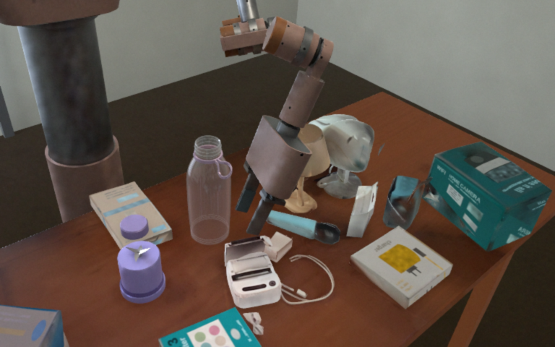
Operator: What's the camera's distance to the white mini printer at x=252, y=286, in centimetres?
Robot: 83.8
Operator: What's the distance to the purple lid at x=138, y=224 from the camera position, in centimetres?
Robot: 92.9
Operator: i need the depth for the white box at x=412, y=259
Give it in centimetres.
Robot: 92.3
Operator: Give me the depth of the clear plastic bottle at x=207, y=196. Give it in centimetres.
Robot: 88.2
